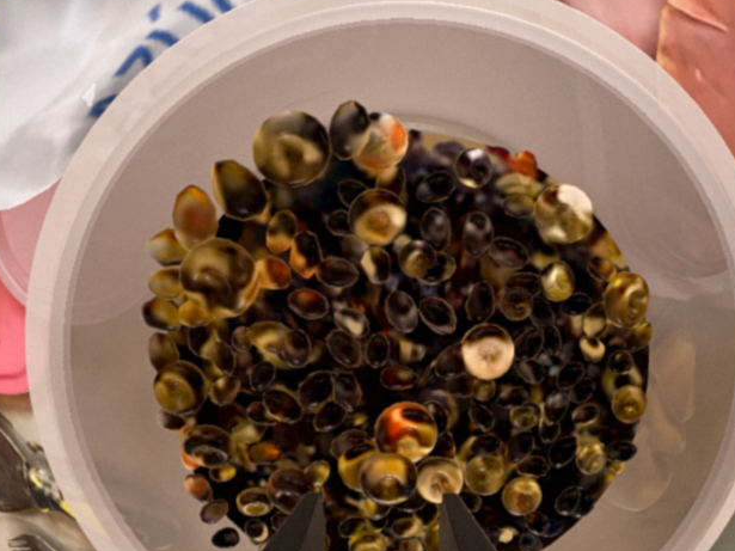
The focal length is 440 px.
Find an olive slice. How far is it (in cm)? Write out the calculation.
Pixel: (405, 439)
Endpoints: (376, 420), (436, 439)
Span in pixels = √((436 − 376)² + (439 − 420)²) = 63 px
Actual span ≈ 1.7 cm
Depth = focal length × actual span ÷ span in pixels = 440 × 1.7 ÷ 63 = 11.9 cm
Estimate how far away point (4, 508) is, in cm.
20.8
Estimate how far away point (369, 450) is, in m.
0.12
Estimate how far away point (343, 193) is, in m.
0.12
